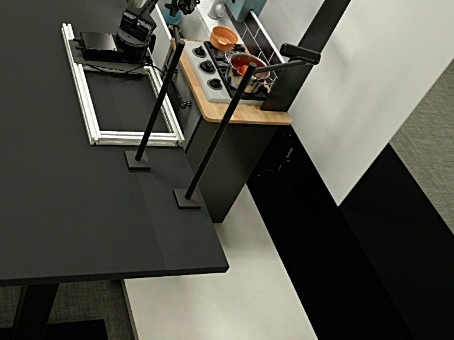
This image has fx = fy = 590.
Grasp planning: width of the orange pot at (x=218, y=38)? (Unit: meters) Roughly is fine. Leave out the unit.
0.1

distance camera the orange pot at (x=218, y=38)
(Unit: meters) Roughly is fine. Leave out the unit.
1.9

